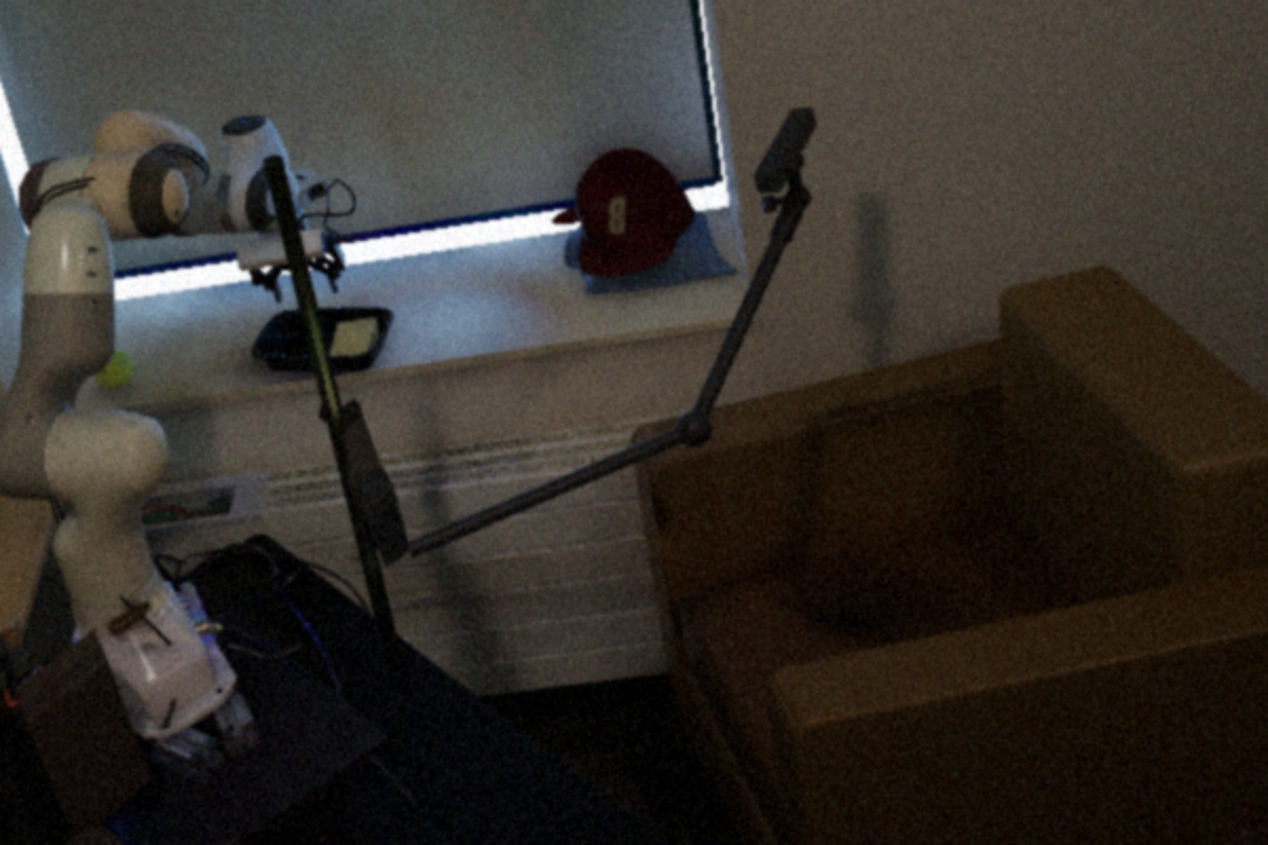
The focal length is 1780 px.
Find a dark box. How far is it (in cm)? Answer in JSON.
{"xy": [83, 710], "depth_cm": 199.3}
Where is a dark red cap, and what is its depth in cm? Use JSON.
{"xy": [637, 193], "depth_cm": 295.2}
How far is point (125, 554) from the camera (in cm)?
216.6
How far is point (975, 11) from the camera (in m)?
2.562
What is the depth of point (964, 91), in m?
2.622
